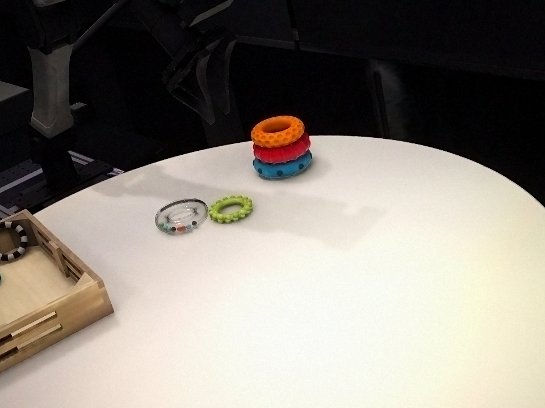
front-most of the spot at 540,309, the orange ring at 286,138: spot at 540,309
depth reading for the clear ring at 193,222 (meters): 1.153
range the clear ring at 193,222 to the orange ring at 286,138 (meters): 0.205
